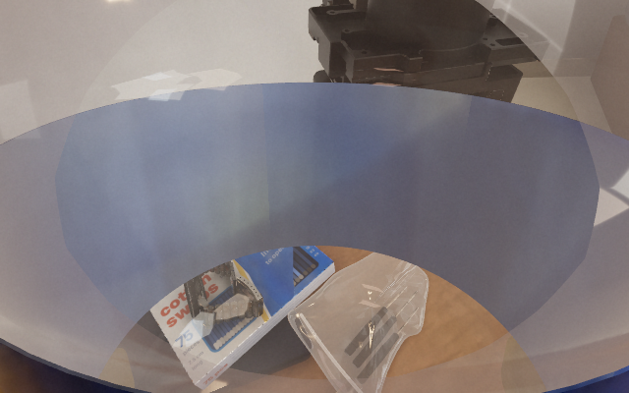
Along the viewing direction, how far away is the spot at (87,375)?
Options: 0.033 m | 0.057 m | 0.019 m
0.019 m

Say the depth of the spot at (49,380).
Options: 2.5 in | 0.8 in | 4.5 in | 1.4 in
0.8 in

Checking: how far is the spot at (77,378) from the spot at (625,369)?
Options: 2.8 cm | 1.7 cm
2.8 cm

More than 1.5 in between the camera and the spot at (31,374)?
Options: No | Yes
No

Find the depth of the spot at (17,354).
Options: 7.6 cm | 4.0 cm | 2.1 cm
2.1 cm

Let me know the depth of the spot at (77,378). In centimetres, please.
1.9 cm.

